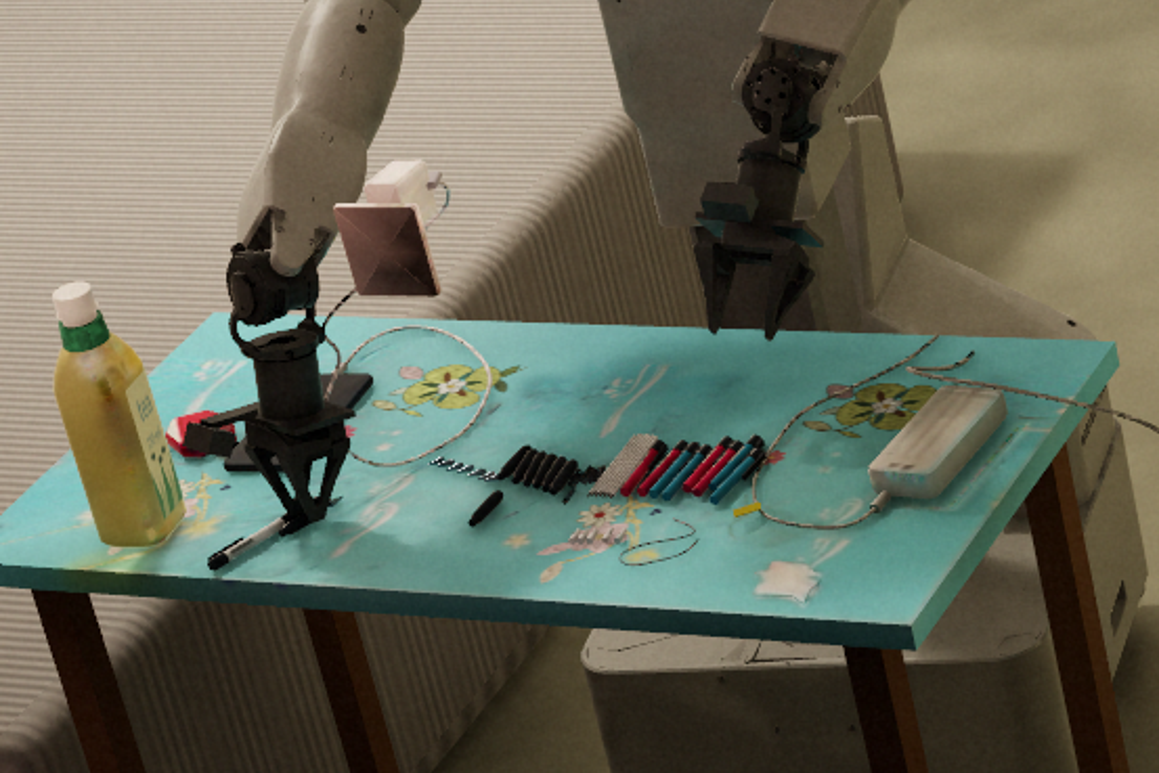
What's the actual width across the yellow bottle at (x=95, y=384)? 0.08 m.
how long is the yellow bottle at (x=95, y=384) 0.22 m.
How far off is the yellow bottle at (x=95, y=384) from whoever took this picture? 3.89 m.
